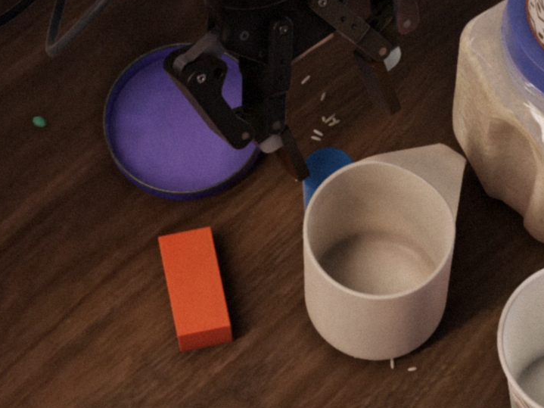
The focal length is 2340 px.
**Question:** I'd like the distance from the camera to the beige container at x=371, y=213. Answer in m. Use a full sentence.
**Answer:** The distance from the camera to the beige container at x=371, y=213 is 1.30 m.

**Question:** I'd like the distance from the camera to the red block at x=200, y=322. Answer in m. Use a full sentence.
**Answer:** The distance from the camera to the red block at x=200, y=322 is 1.29 m.

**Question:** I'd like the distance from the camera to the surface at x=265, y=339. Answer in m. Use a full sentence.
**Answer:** The distance from the camera to the surface at x=265, y=339 is 1.31 m.

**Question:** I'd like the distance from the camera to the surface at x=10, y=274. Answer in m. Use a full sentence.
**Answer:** The distance from the camera to the surface at x=10, y=274 is 1.33 m.

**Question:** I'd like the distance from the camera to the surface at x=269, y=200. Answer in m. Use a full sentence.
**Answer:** The distance from the camera to the surface at x=269, y=200 is 1.34 m.

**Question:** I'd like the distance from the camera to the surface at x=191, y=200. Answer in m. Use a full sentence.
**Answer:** The distance from the camera to the surface at x=191, y=200 is 1.34 m.

